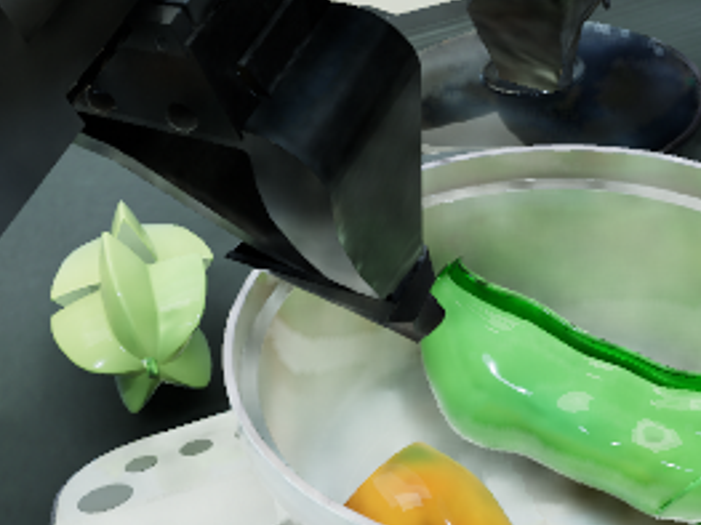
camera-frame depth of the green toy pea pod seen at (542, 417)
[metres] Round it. 0.25 meters
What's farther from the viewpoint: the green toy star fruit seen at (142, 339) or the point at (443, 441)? The green toy star fruit seen at (142, 339)
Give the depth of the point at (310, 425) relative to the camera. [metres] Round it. 0.27 meters
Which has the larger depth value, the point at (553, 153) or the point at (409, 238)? The point at (553, 153)
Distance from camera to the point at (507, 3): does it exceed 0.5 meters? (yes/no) No
